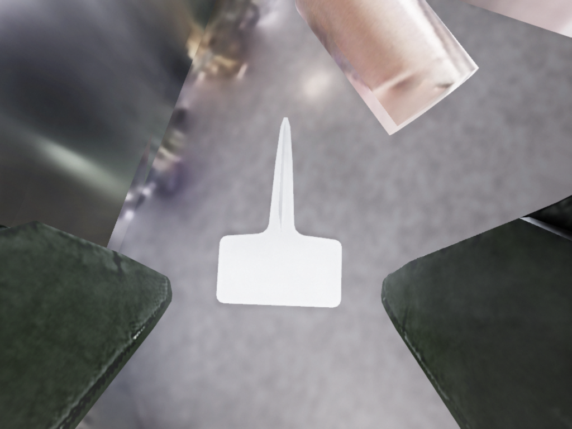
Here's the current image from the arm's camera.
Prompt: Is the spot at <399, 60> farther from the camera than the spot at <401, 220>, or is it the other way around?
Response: The spot at <401, 220>

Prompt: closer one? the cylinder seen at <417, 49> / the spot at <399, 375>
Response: The cylinder seen at <417, 49>

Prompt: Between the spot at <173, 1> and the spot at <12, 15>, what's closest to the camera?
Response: The spot at <12, 15>

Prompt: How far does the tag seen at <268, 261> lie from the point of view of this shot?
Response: 114 millimeters

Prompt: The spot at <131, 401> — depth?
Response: 112 millimeters

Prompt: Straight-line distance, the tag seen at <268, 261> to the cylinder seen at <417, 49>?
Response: 109 millimeters

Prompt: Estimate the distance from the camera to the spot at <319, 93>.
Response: 123 millimeters

